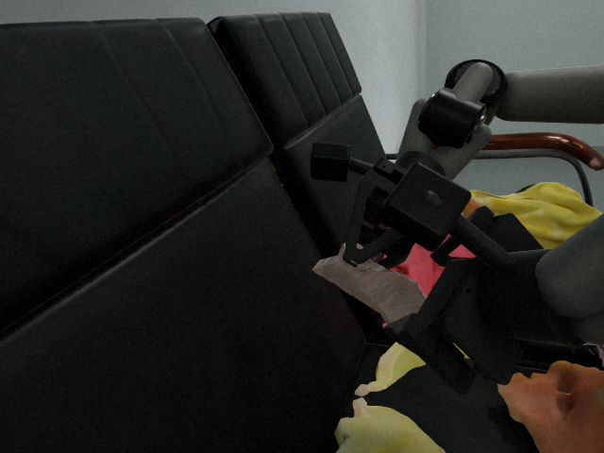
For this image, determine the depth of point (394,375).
Approx. 63.2 cm.

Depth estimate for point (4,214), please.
Approx. 29.6 cm.

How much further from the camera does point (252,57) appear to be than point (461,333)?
Approx. 37.5 cm.

